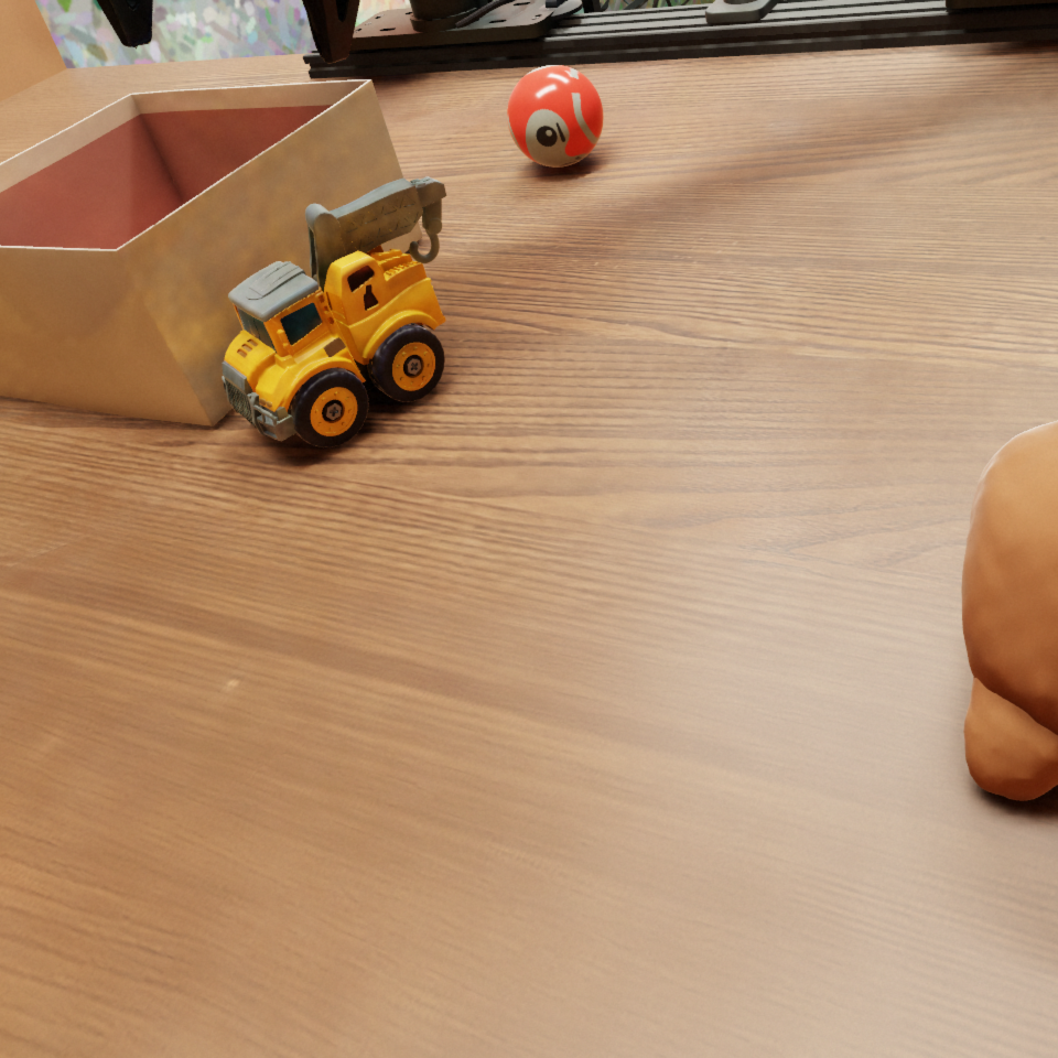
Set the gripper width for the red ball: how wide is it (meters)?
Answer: Around 0.059 metres.
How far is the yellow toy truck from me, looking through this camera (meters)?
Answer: Around 0.443 metres.
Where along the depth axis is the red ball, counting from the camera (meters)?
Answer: Around 0.603 metres.
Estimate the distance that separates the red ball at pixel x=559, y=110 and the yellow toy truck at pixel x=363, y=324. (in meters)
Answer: Around 0.237 metres.
